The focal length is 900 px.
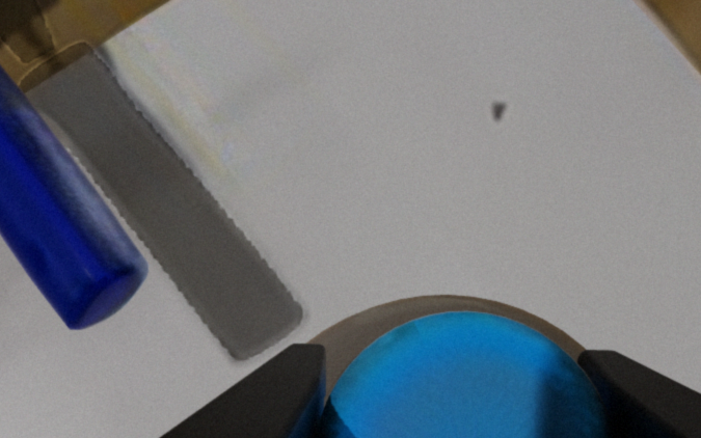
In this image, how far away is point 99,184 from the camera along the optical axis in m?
0.359

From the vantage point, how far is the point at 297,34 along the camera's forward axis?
378 mm

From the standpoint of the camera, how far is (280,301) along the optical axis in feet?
1.130

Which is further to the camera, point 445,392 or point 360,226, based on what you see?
point 360,226

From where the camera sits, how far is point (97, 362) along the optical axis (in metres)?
0.338

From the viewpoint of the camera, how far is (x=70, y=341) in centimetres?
34.0

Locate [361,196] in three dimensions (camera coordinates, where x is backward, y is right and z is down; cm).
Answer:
(-35.7, 0.5, -0.9)

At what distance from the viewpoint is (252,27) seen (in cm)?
37.9

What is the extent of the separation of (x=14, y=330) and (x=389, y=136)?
16.4cm

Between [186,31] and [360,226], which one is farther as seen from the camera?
[186,31]

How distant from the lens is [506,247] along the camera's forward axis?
0.350m

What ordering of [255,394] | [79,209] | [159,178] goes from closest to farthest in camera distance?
[255,394], [79,209], [159,178]

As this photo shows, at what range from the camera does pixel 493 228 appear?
0.352 metres

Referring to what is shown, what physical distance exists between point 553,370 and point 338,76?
291mm

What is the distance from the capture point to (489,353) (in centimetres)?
9.2

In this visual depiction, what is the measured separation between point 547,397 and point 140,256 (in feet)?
0.609

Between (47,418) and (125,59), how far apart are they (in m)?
0.147

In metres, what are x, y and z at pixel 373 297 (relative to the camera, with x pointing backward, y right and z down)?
(-0.345, 0.009, 0.030)

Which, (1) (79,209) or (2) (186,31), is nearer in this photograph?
(1) (79,209)

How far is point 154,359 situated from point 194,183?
0.071m

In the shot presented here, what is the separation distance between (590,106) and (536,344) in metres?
0.292

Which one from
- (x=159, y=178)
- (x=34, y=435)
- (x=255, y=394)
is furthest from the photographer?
(x=159, y=178)

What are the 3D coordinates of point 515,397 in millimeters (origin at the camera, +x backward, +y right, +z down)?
(-91, 17, 18)
